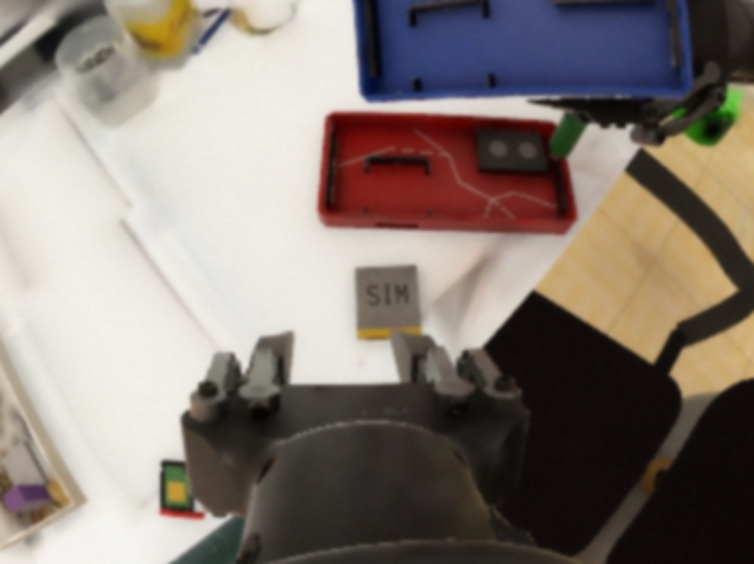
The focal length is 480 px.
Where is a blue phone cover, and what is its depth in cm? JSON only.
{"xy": [597, 1], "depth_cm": 17.3}
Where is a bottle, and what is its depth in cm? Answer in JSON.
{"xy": [150, 1], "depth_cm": 33.1}
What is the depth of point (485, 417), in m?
0.110
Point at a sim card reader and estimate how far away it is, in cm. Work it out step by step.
Position in the image: (379, 287)
Opposite edges: (356, 304), (418, 300)
Apparent size = √((418 − 356)² + (304 − 300)²) = 62 px
Actual size ≈ 3.7 cm
Depth = focal length × actual size ÷ apparent size = 480 × 3.7 ÷ 62 = 28.6 cm
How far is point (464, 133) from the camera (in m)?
0.330
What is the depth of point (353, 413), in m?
0.118
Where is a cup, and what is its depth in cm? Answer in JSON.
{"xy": [86, 71], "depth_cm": 35.8}
